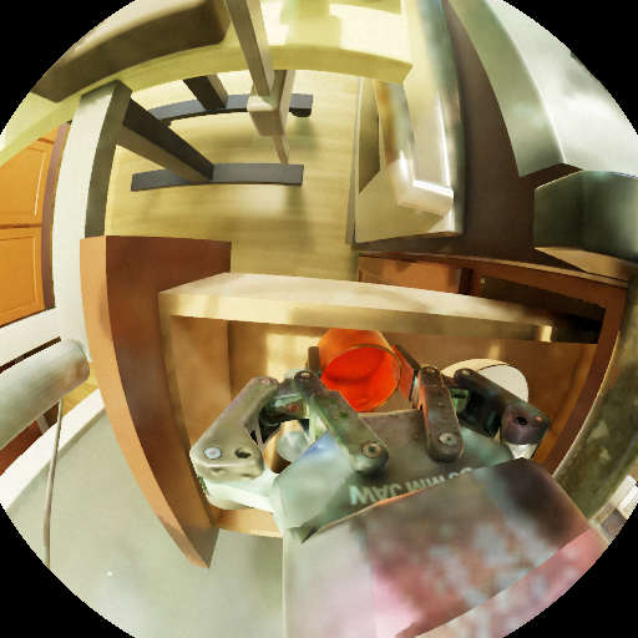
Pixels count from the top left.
Tell me how far into the scene point 396,166 sits, measured from the camera.
6.9 in
Tell me how far into the scene point 452,160 sits, measured from the camera.
7.0 in
Tell me how far into the scene point 516,246 sits, measured from the camera.
5.2 in
Tell me how far into the scene point 425,583 sits, measured from the camera.
0.7 in
Tell me how far into the scene point 241,464 sits, measured from the camera.
2.5 in
Tell me how far into the scene point 269,516 sits, measured from the camera.
6.6 in
Distance of point 307,424 from the lens?
4.5 in
